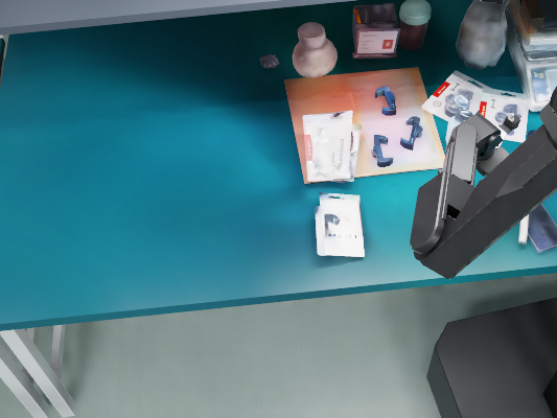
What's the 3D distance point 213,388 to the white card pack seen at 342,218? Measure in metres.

0.9

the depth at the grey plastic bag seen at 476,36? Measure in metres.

2.0

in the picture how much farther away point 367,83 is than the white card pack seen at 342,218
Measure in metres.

0.3

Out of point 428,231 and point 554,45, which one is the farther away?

point 554,45

